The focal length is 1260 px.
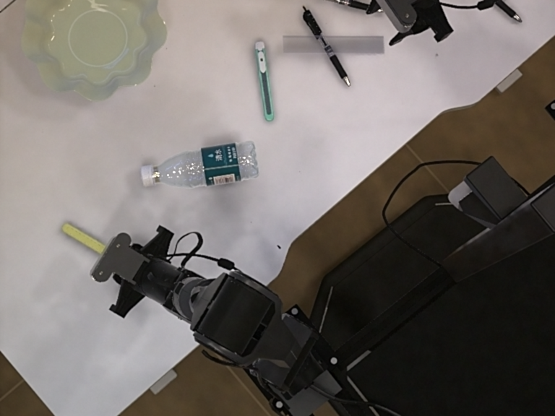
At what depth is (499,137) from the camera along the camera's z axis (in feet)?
8.89

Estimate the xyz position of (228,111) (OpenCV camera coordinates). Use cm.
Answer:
(-7.6, -15.0, 195.2)

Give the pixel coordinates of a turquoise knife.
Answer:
(259, 50)

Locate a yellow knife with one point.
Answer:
(87, 240)

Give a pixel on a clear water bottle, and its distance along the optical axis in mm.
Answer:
(210,173), 1882 mm

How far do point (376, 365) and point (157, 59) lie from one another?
584 mm

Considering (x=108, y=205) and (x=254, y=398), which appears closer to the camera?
(x=108, y=205)

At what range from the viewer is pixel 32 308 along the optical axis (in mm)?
1908

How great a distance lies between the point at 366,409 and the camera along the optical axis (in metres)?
1.88

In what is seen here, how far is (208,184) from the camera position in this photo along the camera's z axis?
1897 mm

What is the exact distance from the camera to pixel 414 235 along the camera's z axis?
100.51 inches

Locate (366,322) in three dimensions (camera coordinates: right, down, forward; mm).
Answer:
(180, 231, 2528)

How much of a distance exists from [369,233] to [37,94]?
951mm

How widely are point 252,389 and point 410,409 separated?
778 mm

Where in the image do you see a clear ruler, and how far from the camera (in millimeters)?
(339,47), 1956 millimeters

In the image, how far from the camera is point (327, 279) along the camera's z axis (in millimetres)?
2560

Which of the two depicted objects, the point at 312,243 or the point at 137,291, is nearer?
the point at 137,291

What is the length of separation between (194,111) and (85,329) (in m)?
0.37

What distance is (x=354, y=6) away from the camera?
6.452ft

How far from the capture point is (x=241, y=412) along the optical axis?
2.63 meters

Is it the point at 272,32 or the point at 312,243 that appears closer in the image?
the point at 272,32
